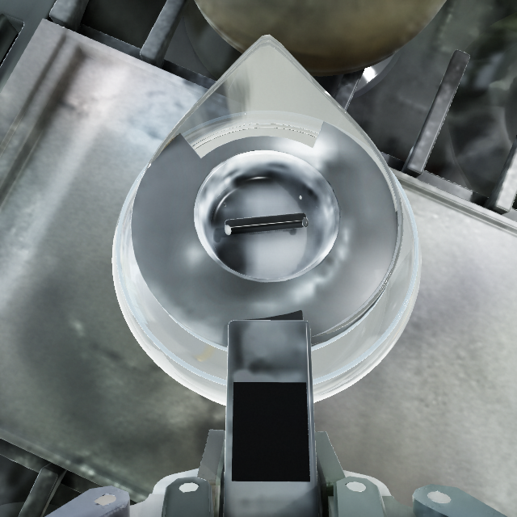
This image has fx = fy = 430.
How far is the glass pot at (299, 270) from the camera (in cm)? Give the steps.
Physical size: about 11.4 cm
Edges: (144, 349), (413, 214)
Size in pixels = sqrt((413 - 144)^2 + (349 - 214)^2) = 301 px
Depth = focal length * physical size / size in pixels = 430 * 11.4 / 301 = 16.3 cm
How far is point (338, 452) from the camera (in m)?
0.239
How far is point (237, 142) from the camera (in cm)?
15.8
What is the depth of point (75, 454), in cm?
23.6
